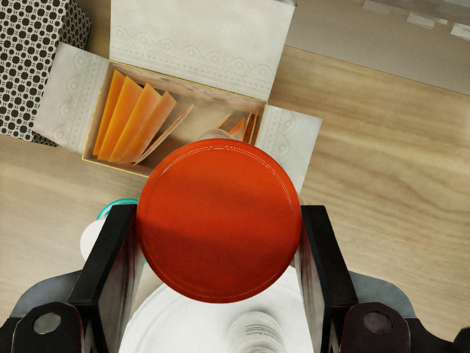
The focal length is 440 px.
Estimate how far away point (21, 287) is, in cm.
37.9
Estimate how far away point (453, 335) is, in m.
0.378
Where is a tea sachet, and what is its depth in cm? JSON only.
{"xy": [142, 140], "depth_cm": 32.5}
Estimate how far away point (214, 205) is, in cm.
11.7
